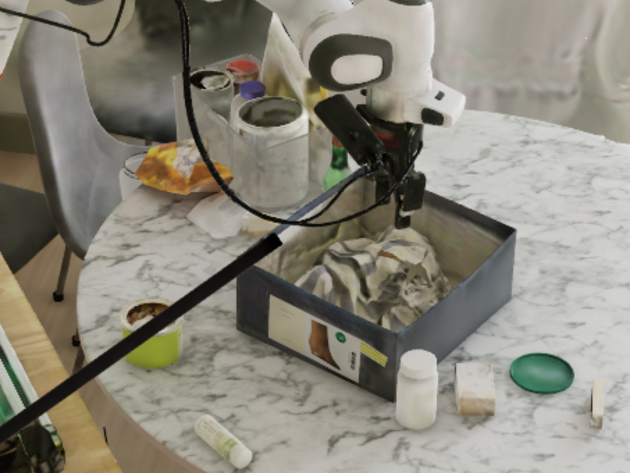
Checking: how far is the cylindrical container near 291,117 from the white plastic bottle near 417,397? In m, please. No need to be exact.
0.6
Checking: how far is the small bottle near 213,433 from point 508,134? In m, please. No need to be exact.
0.9
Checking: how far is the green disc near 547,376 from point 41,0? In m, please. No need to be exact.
2.0
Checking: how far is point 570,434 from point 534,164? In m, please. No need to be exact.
0.7
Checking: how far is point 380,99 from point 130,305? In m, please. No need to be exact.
0.4
